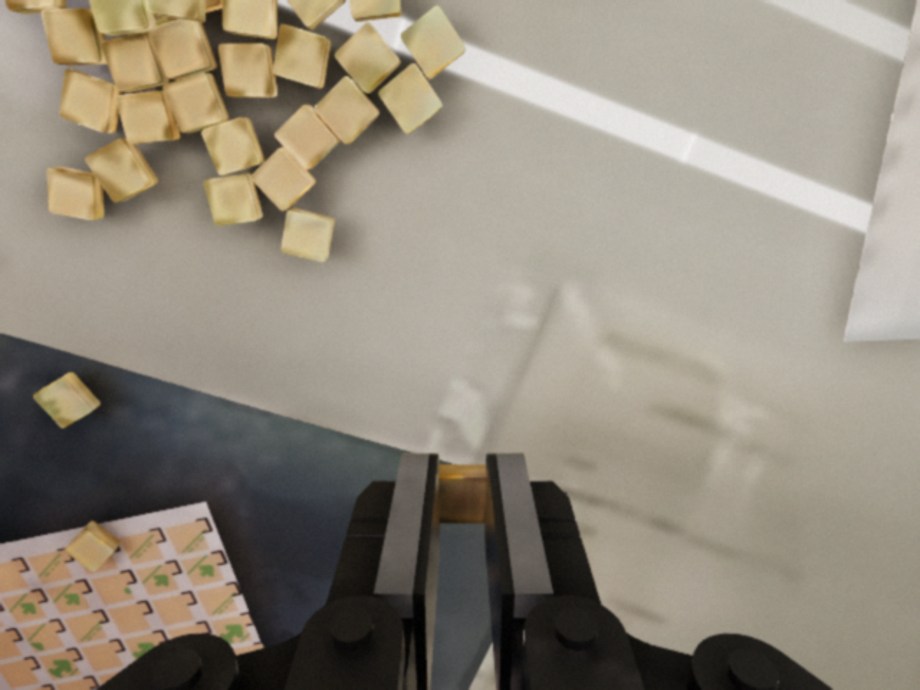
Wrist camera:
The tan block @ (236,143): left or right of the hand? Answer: left
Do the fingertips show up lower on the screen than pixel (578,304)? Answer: yes
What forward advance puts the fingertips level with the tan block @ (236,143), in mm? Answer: 55
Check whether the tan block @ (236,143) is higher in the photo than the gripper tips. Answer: yes
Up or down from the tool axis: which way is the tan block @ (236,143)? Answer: up
